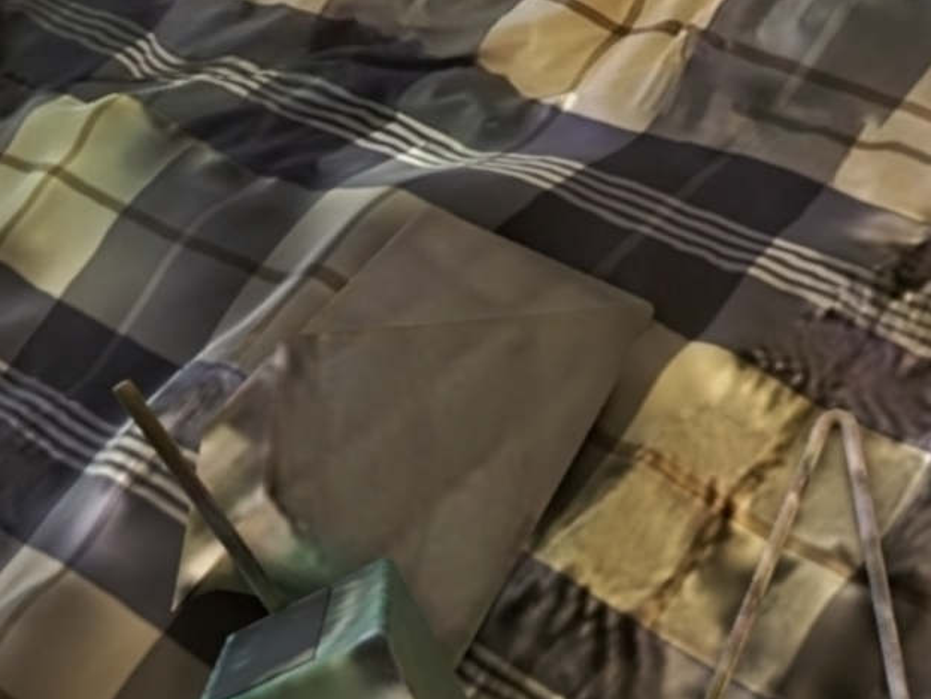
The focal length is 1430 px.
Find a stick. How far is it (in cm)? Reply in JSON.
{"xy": [157, 442], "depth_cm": 70.3}
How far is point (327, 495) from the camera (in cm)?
75.3
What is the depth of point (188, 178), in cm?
104.7
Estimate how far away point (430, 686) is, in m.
0.694
